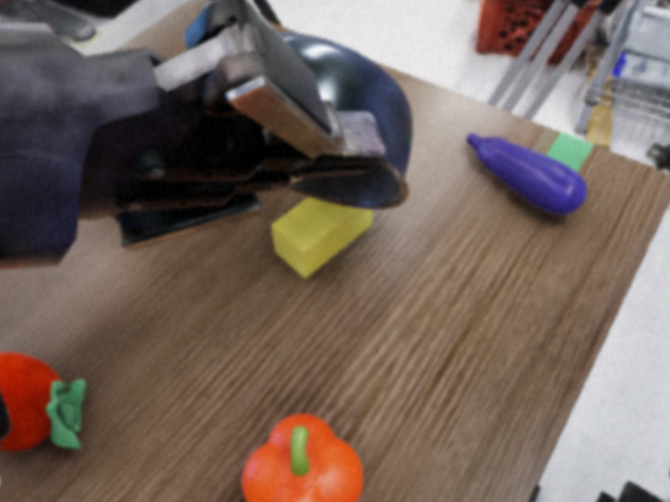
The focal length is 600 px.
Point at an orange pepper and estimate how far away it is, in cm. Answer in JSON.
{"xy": [321, 499], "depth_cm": 23.5}
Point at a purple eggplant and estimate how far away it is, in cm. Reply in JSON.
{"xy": [512, 166], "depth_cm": 38.6}
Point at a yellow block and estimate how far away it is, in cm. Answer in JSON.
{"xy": [309, 236], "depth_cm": 35.2}
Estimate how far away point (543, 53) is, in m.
1.09
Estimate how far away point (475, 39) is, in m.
1.67
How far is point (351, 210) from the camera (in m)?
0.36
